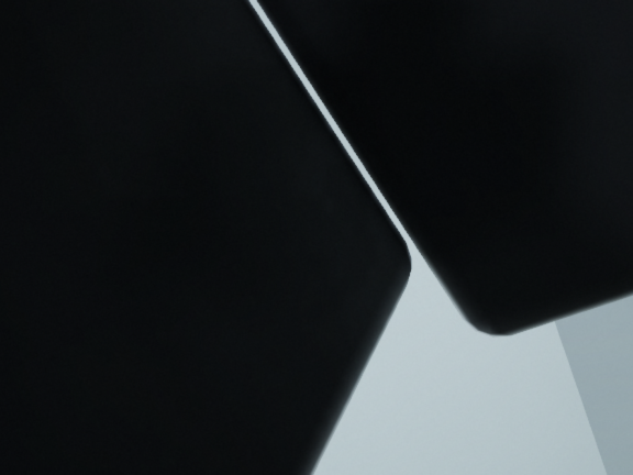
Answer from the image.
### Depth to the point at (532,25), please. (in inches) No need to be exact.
I'd estimate 19 in.

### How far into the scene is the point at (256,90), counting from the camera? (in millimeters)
The point at (256,90) sits about 518 mm away.

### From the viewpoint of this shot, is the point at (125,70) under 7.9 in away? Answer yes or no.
no

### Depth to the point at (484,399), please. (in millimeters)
It's 1254 mm away.

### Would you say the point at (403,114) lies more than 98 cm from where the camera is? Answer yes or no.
no

